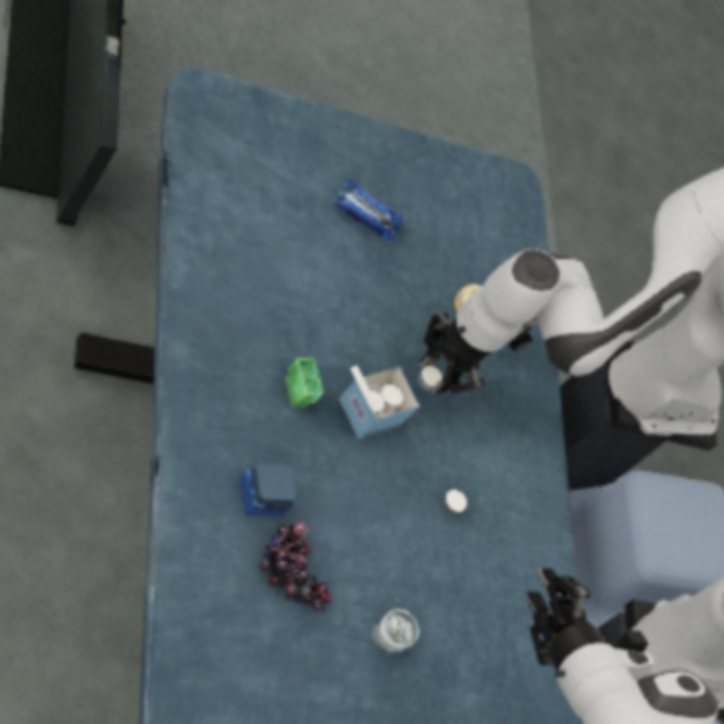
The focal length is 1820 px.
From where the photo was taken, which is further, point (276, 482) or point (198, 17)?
point (198, 17)

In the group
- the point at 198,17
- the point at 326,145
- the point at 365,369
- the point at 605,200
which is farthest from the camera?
the point at 605,200

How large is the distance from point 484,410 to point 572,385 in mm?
309

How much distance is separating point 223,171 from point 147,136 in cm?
99.5

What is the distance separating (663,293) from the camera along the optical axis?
2599mm

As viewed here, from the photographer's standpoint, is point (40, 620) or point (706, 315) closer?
point (706, 315)

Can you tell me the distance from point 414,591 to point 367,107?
1.779 m

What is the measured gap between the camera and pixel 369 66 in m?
4.368

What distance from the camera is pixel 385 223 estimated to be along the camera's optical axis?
10.098 ft

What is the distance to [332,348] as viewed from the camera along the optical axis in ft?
9.679

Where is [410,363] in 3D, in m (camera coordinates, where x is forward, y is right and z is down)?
(3.006, 0.080, 0.002)

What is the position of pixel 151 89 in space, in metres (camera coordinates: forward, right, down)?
(4.043, -0.466, -0.603)

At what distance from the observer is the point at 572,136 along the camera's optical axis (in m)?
4.565

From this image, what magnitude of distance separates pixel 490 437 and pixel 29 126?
54.19 inches

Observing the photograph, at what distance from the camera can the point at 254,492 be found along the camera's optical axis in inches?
106.91

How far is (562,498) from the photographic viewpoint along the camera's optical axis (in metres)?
3.010

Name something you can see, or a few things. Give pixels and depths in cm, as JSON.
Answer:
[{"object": "screen", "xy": [42, 153], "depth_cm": 382.0}, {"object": "blue snack packet", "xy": [367, 204], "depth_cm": 307.7}, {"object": "light blue box", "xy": [352, 406], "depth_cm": 287.9}, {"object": "blue block", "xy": [266, 498], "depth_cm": 269.6}]

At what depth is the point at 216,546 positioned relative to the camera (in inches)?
105.89
